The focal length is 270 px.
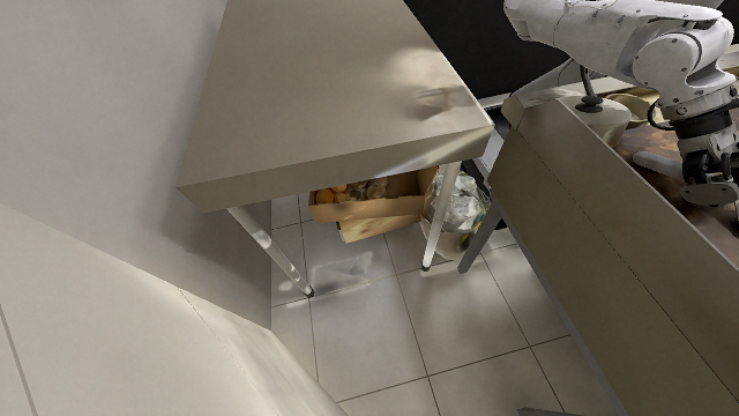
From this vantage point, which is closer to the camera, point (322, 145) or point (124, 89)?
point (322, 145)

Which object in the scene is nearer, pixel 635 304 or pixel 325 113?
pixel 635 304

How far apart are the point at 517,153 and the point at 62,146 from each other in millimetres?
957

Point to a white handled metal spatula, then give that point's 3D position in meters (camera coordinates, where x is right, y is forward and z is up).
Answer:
[662, 163], at (0.537, 0.488, 0.082)

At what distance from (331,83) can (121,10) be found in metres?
0.588

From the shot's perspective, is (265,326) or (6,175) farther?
(265,326)

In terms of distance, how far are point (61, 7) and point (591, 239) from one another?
1.153 metres

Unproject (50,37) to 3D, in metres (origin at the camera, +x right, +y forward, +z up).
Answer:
(-0.601, 0.500, 0.321)

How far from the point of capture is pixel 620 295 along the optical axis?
48.2 cm

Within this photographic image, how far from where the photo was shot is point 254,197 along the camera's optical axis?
607 millimetres

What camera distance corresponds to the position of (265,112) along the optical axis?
0.658 metres

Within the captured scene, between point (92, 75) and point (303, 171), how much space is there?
500 millimetres

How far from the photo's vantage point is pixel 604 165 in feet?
1.503

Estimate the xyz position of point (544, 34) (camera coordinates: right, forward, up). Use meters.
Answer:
(0.369, 0.560, 0.367)

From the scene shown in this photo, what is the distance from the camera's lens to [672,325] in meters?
0.408

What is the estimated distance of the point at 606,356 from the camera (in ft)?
1.776

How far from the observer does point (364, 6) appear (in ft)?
3.228

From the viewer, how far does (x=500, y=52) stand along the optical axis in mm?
1801
